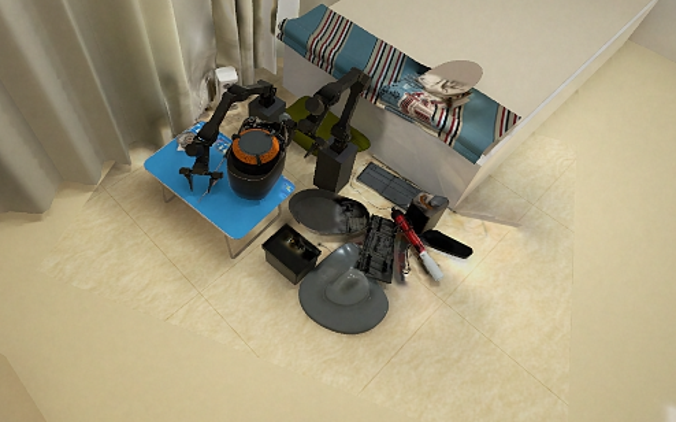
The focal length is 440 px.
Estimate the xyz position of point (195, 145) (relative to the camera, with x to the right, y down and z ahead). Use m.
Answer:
(-0.588, -0.268, 1.750)

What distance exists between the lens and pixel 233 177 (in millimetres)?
1806

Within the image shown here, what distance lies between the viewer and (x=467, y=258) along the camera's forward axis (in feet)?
7.411

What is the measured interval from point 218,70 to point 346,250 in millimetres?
1243

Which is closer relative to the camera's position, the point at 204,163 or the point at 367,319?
the point at 204,163

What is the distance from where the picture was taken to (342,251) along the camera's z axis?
2.149 meters

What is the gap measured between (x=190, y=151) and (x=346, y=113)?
703 millimetres

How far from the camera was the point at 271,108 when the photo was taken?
7.442ft

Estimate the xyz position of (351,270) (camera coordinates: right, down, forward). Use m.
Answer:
(0.050, 0.274, 2.054)

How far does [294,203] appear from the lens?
2.276m

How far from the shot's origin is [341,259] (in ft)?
6.951

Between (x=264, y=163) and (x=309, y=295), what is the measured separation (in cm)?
62.8

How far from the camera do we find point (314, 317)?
1949 millimetres

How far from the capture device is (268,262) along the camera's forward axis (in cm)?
207.8

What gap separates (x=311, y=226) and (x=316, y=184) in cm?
25.7

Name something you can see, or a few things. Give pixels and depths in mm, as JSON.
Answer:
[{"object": "red cylinder", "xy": [430, 263], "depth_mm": 2142}, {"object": "black oval shell", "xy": [337, 218], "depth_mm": 2289}]
